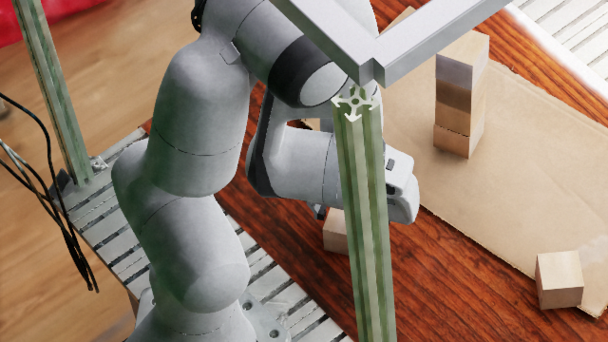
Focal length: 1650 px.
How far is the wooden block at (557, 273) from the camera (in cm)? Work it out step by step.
Physical size: about 8.3 cm
Edges: (556, 251), (561, 307)
Apparent size = sqrt((561 - 556)^2 + (307 - 251)^2) = 56 px
Depth = focal length * physical size / apparent size = 1650 * 8.3 / 56 = 244.6 cm
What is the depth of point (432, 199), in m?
2.519
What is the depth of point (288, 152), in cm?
220.0
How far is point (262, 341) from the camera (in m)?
2.390
